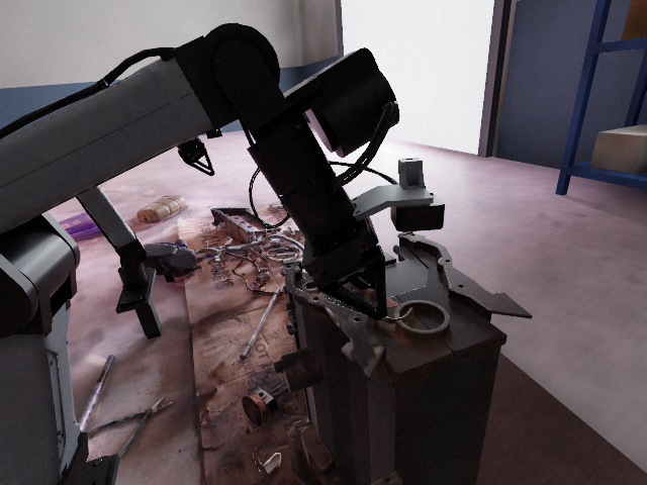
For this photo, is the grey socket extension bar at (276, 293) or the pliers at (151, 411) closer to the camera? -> the pliers
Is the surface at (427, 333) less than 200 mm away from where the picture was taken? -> no
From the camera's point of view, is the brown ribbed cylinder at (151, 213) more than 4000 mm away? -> no
